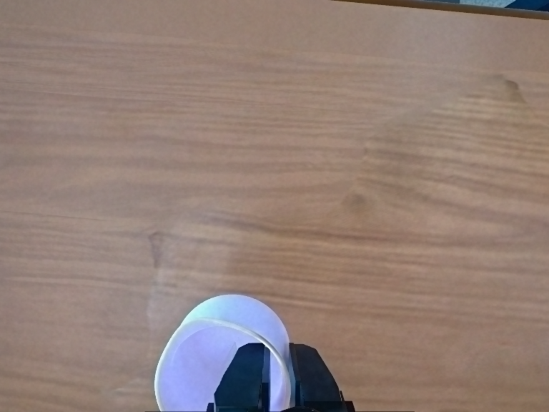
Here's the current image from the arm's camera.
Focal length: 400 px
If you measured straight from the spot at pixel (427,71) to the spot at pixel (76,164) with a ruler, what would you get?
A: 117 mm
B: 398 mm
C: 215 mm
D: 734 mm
C
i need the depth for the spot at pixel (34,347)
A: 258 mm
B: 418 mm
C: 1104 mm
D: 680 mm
A
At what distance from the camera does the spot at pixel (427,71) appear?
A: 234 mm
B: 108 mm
A
